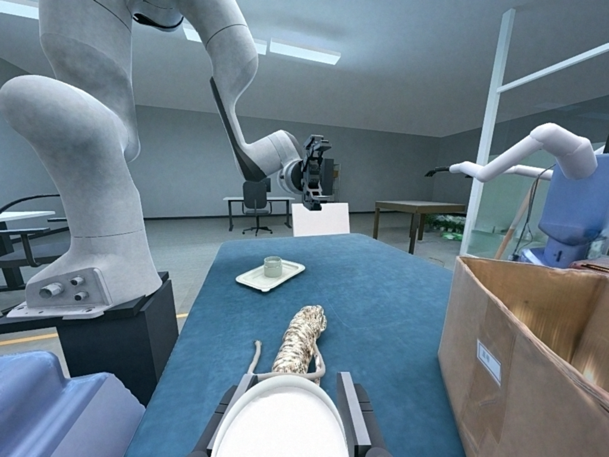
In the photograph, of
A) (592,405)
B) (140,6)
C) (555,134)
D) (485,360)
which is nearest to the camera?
(592,405)

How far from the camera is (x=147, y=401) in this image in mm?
433

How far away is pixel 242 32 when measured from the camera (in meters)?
0.419

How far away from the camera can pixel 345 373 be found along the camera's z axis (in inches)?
4.28

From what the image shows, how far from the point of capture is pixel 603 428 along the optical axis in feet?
0.246

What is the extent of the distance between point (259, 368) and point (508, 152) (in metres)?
1.379

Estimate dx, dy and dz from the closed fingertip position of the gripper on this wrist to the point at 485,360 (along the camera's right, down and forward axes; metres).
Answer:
(0.159, 0.021, 0.056)

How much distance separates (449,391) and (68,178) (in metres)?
0.633

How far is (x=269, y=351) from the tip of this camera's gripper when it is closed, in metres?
0.214

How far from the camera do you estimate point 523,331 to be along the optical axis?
122 mm

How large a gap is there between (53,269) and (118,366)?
228 millimetres

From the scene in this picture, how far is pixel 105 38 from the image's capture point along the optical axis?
12.88 inches

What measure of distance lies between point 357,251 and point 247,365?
1.916ft

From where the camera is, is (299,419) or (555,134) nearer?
(299,419)

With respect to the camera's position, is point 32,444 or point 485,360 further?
point 32,444

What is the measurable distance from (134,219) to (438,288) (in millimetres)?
715

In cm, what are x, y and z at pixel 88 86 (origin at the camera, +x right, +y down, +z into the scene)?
(-39.7, -26.1, 35.9)

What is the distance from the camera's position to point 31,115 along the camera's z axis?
256 millimetres

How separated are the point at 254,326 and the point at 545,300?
1.316 feet

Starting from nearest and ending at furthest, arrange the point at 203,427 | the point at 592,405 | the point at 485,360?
the point at 592,405
the point at 485,360
the point at 203,427

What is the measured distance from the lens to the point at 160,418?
0.686ft

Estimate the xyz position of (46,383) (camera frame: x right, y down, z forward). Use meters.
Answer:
(-0.334, 0.200, 0.251)

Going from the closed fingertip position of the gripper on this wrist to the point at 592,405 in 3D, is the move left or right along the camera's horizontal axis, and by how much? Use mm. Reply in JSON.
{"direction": "right", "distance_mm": 121}

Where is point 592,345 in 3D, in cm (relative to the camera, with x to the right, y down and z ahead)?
(30.5, 12.4, 20.6)

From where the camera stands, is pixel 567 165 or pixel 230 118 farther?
pixel 567 165

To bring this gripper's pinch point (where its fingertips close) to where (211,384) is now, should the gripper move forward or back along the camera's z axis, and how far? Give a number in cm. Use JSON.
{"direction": "forward", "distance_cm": 13.6}

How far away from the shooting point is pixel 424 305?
1.367ft
